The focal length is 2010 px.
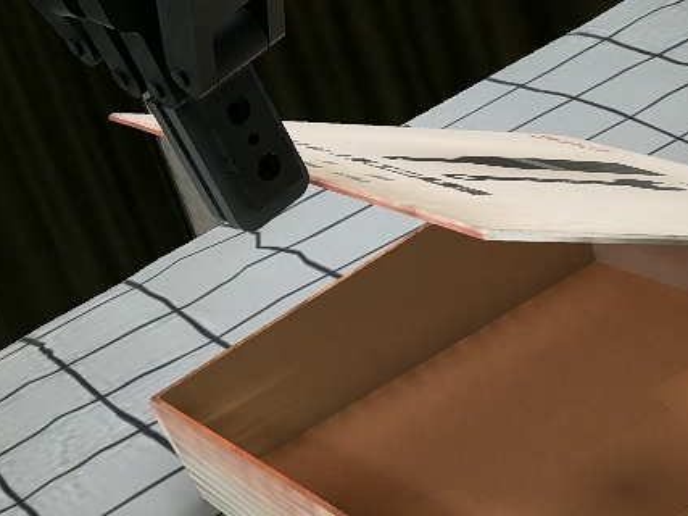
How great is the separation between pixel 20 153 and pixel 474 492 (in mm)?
682

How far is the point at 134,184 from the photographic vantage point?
1345mm

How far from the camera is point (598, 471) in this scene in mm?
566

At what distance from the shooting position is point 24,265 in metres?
1.188

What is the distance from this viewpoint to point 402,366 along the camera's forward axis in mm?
653

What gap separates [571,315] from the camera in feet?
2.145

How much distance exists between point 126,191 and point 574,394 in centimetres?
75.8

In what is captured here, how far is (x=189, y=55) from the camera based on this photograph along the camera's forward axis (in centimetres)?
42.0

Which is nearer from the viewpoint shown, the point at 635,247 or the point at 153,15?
the point at 153,15

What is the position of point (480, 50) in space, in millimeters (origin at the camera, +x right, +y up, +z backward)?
(88, 133, -1291)

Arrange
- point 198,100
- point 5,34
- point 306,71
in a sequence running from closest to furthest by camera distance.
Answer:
point 198,100 < point 5,34 < point 306,71

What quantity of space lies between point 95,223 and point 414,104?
0.741 ft

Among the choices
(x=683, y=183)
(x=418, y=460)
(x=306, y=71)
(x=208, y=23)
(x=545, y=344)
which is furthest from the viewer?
(x=306, y=71)

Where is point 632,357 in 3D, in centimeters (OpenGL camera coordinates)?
(8.9, -3.0, -61.7)

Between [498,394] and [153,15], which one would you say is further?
[498,394]

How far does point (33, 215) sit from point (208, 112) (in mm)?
772

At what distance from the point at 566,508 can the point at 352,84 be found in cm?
81.4

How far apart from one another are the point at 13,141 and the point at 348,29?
249 millimetres

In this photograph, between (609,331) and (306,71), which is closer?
(609,331)

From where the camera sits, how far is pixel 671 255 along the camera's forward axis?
0.644 m

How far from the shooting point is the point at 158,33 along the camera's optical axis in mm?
438

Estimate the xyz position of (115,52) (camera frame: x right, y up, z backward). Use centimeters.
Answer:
(-5.2, 4.7, -45.7)

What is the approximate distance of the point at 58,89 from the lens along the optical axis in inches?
49.88
